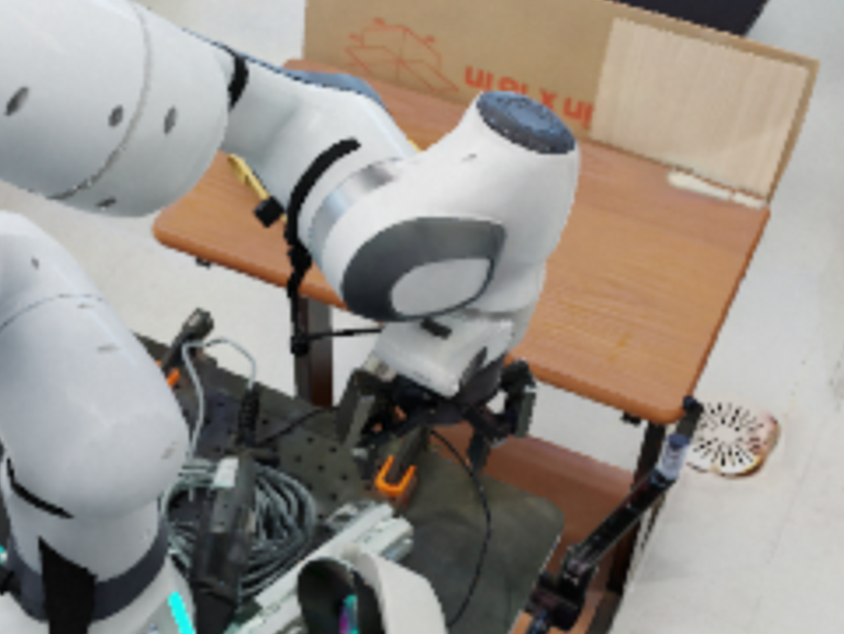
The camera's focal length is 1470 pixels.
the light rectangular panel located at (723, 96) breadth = 0.5 feet.
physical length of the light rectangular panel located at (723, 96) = 0.7 feet.
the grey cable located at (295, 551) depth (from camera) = 4.4 feet.
